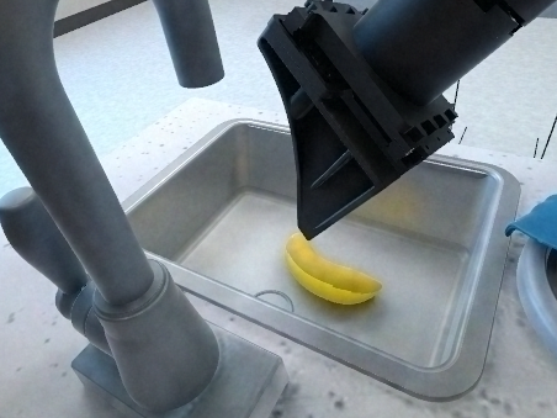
Operator: Say whether the tap spout seen at (53, 142) is located less than 200 mm from the camera that shot this.
Robot: Yes.
Operator: Camera distance of the yellow toy banana seen at (340, 290) in mm? Just the number.
Robot: 287
Operator: Which is the far one, the surface at (196, 299) or the surface at (502, 73)?
Robot: surface at (502, 73)
Operator: Determine whether the surface at (542, 162) is positioned at a distance of less than 680 mm from the camera.
Robot: Yes.
Operator: So is the surface at (205, 308) further from the camera than 400 mm, would you say?
Robot: No.
Operator: From the camera's point of view, is the surface at (255, 131) or the surface at (3, 292) farther away?
Robot: surface at (255, 131)
Operator: From the camera, how far is the surface at (377, 172) in mm? Just the number.
Robot: 190
